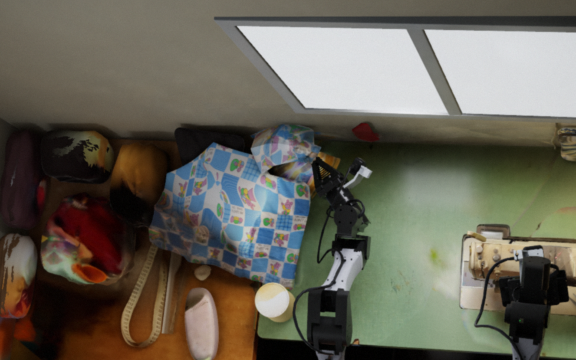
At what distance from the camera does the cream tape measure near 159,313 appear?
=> 351 centimetres
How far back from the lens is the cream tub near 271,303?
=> 333 centimetres
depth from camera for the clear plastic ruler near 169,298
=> 352 centimetres
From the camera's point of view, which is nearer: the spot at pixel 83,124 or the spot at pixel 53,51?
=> The spot at pixel 53,51
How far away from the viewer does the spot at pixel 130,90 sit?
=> 319 centimetres
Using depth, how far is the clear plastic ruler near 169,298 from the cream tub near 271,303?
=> 32 centimetres
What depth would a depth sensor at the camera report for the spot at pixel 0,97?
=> 336 centimetres
